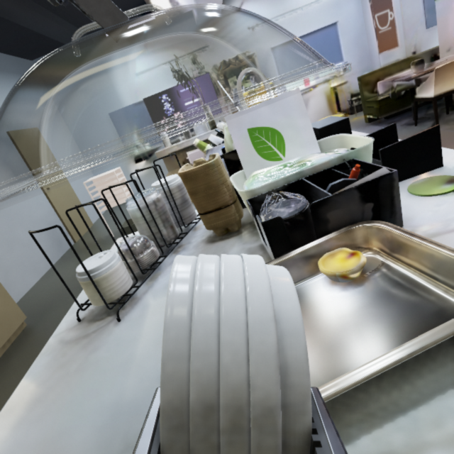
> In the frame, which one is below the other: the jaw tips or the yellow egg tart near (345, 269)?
In the frame, the jaw tips are below the yellow egg tart near (345, 269).
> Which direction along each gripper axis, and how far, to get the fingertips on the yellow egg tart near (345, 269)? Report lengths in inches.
It's 7 inches right, 3 inches down and 13 inches forward in the gripper's frame.
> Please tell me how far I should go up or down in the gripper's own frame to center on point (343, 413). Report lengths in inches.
The up/down move of the end effector in its own frame that lines it up with point (343, 413) is 6 inches down.
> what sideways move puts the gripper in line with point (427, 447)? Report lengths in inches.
About 6 inches right, I think.
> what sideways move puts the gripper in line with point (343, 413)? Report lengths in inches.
About 4 inches right, I think.
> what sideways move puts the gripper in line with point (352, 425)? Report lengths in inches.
About 4 inches right, I think.
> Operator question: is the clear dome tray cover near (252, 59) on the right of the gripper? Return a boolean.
true
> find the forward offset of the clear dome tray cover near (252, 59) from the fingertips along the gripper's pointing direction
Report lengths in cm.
19 centimeters.
